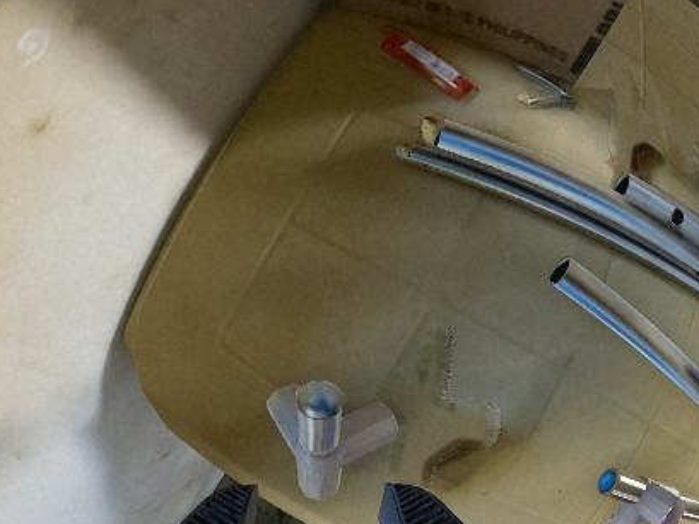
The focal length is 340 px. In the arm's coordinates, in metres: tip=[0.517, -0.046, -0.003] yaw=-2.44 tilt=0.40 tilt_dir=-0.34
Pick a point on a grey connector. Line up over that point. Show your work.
Grey connector: at (318, 448)
Spot straight below the gripper: (344, 439)
Offset right in the image ~ -0.011 m
Offset up in the image ~ 0.000 m
Image right, in the arm's axes = (cos(yaw), sin(yaw)) = (cos(-2.44), sin(-2.44)) = (-0.764, -0.645)
Image up, in the arm's axes = (-sin(yaw), cos(yaw)) = (0.645, -0.764)
Move = offset right * image right + offset up * image up = -0.011 * (-0.764, -0.645) + 0.000 * (0.645, -0.764) = (0.008, 0.007) m
Goal = tip + move = (0.517, -0.046) + (0.008, 0.007) = (0.525, -0.039) m
Distance to move = sqrt(0.008**2 + 0.007**2) = 0.011 m
Lined up before the move (within 0.02 m)? 0.011 < 0.02, so yes
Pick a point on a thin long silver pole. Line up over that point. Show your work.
Thin long silver pole: at (652, 255)
Spot straight below the gripper: (344, 439)
Offset right in the image ~ 0.225 m
Offset up in the image ~ 0.096 m
Image right, in the arm's axes = (cos(yaw), sin(yaw)) = (cos(-2.44), sin(-2.44)) = (-0.764, -0.645)
Image up, in the arm's axes = (-sin(yaw), cos(yaw)) = (0.645, -0.764)
Move = offset right * image right + offset up * image up = 0.225 * (-0.764, -0.645) + 0.096 * (0.645, -0.764) = (-0.110, -0.218) m
Goal = tip + move = (0.517, -0.046) + (-0.110, -0.218) = (0.407, -0.264) m
Distance to move = sqrt((-0.110)**2 + (-0.218)**2) = 0.244 m
Lined up before the move (within 0.02 m)? 0.244 >= 0.02, so no
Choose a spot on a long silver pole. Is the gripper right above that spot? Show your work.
Long silver pole: at (674, 364)
Spot straight below the gripper: (344, 439)
Offset right in the image ~ 0.238 m
Offset up in the image ~ 0.016 m
Image right, in the arm's axes = (cos(yaw), sin(yaw)) = (cos(-2.44), sin(-2.44)) = (-0.764, -0.645)
Image up, in the arm's axes = (-sin(yaw), cos(yaw)) = (0.645, -0.764)
Move = offset right * image right + offset up * image up = 0.238 * (-0.764, -0.645) + 0.016 * (0.645, -0.764) = (-0.172, -0.166) m
Goal = tip + move = (0.517, -0.046) + (-0.172, -0.166) = (0.345, -0.212) m
Distance to move = sqrt((-0.172)**2 + (-0.166)**2) = 0.239 m
Lined up (within 0.02 m)? 0.239 >= 0.02, so no
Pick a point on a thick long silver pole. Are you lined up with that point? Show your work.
Thick long silver pole: at (593, 192)
Spot straight below the gripper: (344, 439)
Offset right in the image ~ 0.167 m
Offset up in the image ~ 0.138 m
Image right, in the arm's axes = (cos(yaw), sin(yaw)) = (cos(-2.44), sin(-2.44)) = (-0.764, -0.645)
Image up, in the arm's axes = (-sin(yaw), cos(yaw)) = (0.645, -0.764)
Move = offset right * image right + offset up * image up = 0.167 * (-0.764, -0.645) + 0.138 * (0.645, -0.764) = (-0.039, -0.213) m
Goal = tip + move = (0.517, -0.046) + (-0.039, -0.213) = (0.478, -0.259) m
Distance to move = sqrt((-0.039)**2 + (-0.213)**2) = 0.217 m
Lined up (within 0.02 m)? 0.217 >= 0.02, so no
